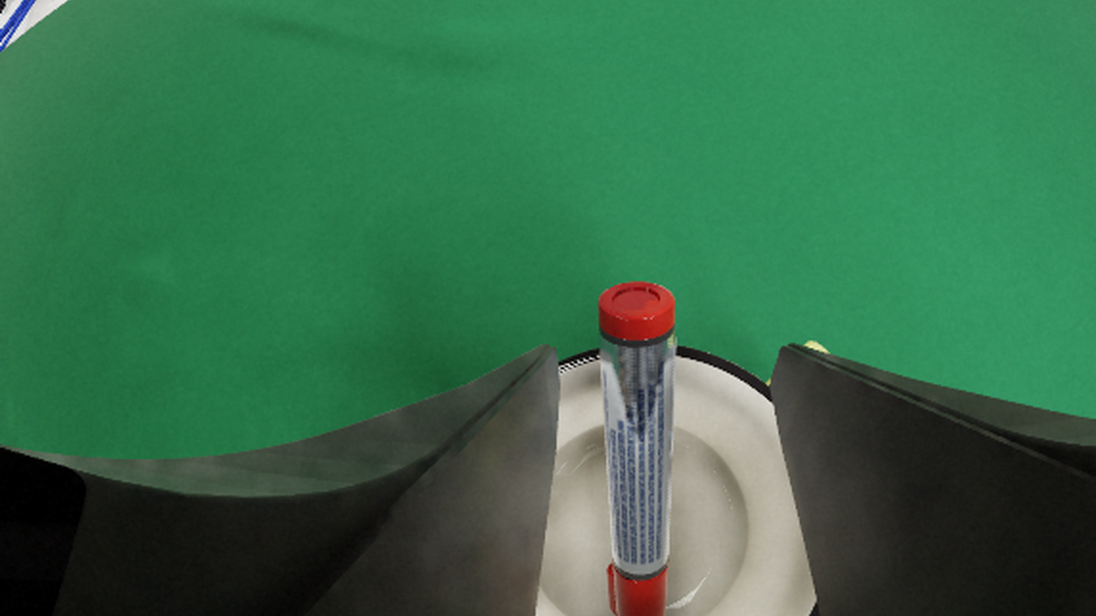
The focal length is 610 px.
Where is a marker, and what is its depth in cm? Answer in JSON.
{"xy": [630, 352], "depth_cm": 12.8}
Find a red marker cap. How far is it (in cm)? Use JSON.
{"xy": [647, 611], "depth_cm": 17.8}
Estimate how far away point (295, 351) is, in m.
0.242
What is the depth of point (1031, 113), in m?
0.291
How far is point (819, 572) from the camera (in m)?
0.081
